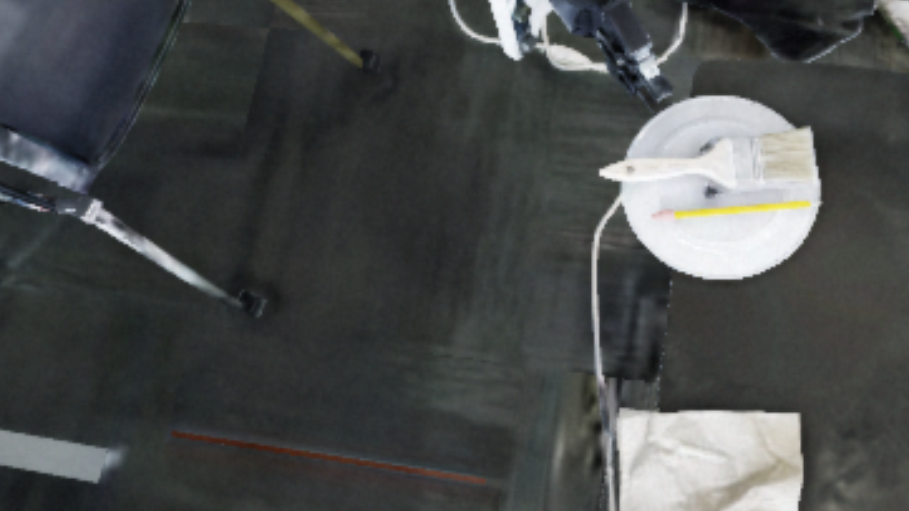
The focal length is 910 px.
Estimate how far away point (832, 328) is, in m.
0.840
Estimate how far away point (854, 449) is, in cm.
80.4
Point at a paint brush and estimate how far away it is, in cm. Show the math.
Pixel: (736, 164)
Edge pixels: (617, 180), (815, 156)
Size in the image = sqrt((815 - 617)^2 + (180 - 156)^2) = 199 px
Actual size: about 19.1 cm
Distance = focal length * actual size / size in the image = 910 * 19.1 / 199 = 87.3 cm
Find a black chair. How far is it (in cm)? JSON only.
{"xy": [46, 46], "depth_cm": 118.1}
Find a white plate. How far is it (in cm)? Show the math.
Pixel: (696, 250)
Edge pixels: (626, 215), (802, 239)
Size in the image = sqrt((802 - 626)^2 + (239 - 215)^2) = 178 px
Actual size: about 16.8 cm
Distance = focal length * actual size / size in the image = 910 * 16.8 / 178 = 85.9 cm
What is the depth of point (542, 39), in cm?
176.8
